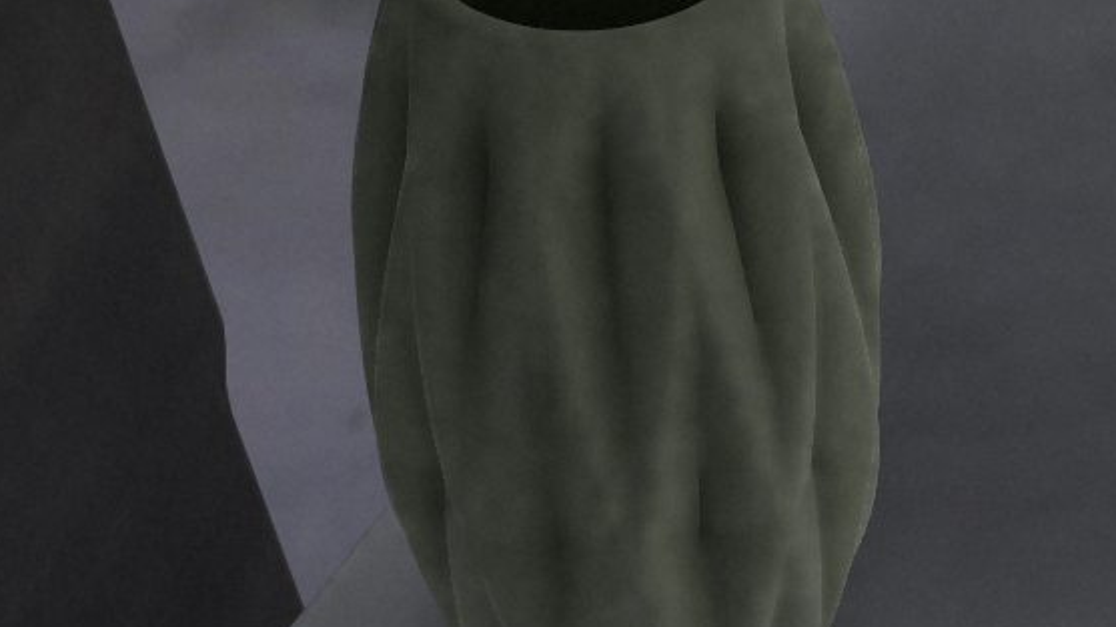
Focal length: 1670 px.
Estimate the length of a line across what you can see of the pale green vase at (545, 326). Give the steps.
Physical span: about 4.9 cm
Endpoints: (361, 338), (879, 305)
Span in pixels = sqrt((879 - 361)^2 + (338 - 305)^2) = 519 px
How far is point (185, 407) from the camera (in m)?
0.37
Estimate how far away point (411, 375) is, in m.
0.15
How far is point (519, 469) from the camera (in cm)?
15.1
